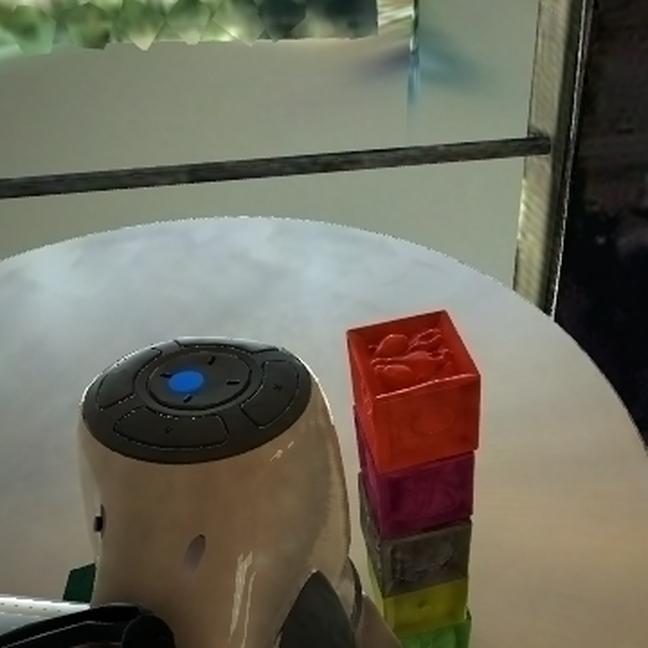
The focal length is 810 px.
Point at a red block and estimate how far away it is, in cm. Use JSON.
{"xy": [409, 368], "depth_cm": 39.5}
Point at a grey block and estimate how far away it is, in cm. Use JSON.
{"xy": [391, 564], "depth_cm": 45.9}
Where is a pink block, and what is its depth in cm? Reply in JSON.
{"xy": [429, 486], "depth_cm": 43.1}
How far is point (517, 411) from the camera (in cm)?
81.7
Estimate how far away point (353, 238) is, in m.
1.045
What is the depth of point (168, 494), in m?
0.219
